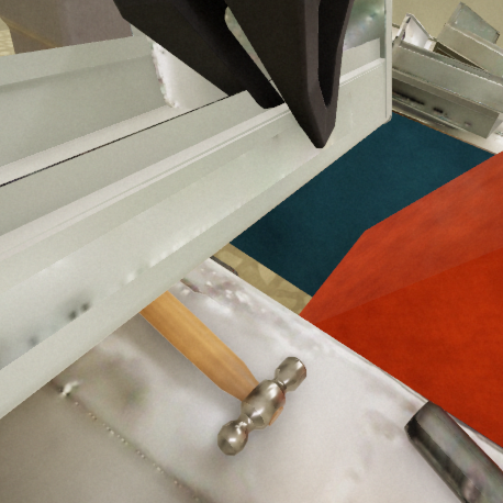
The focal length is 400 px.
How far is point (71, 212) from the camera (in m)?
0.068
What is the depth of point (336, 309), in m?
0.434
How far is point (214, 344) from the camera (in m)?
0.313
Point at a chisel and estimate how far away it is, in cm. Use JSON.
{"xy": [480, 489], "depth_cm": 25.7}
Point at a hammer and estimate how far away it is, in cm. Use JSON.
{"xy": [234, 436], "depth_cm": 26.3}
